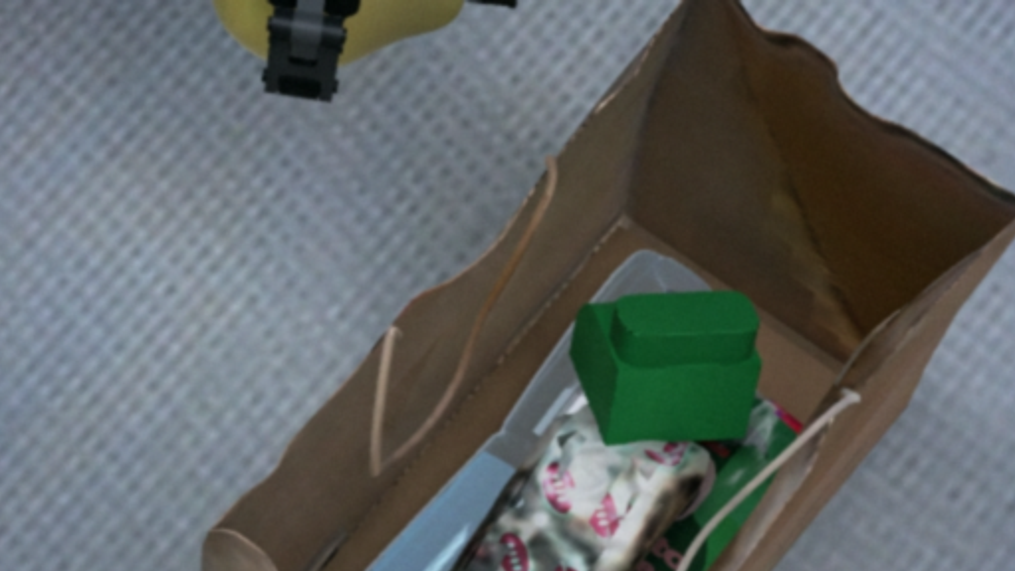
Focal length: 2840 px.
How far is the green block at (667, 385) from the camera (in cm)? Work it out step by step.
Physical span ≈ 6.3 cm
Endpoints: (662, 293), (670, 441)
Span in pixels = √((670 - 662)² + (441 - 293)²) = 148 px
Depth = focal length × physical span / span in pixels = 2840 × 6.3 / 148 = 120.9 cm
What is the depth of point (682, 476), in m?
1.17
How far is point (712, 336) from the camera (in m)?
1.15
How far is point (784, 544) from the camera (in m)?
1.23
